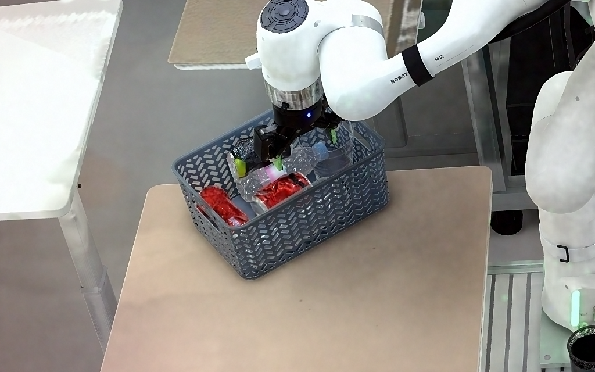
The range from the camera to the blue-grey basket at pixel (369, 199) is three hundred twenty-eight centimetres.
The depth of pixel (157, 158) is four hundred eighty-six centimetres.
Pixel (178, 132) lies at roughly four hundred ninety-two centimetres from the camera.
